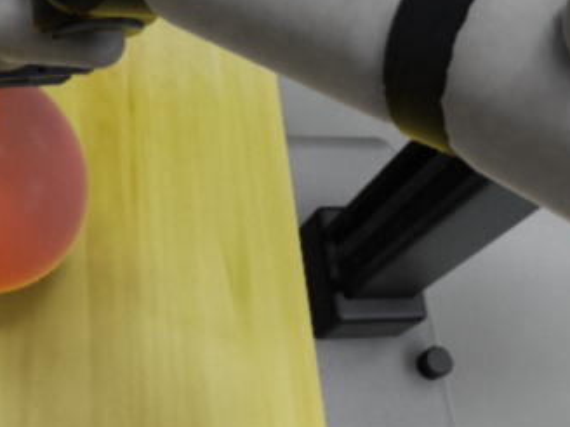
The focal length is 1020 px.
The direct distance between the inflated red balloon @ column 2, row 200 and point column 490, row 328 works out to 121.8 centimetres.
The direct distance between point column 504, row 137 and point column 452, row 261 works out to 95.8 centimetres.
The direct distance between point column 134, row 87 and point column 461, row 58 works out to 53.9 centimetres.
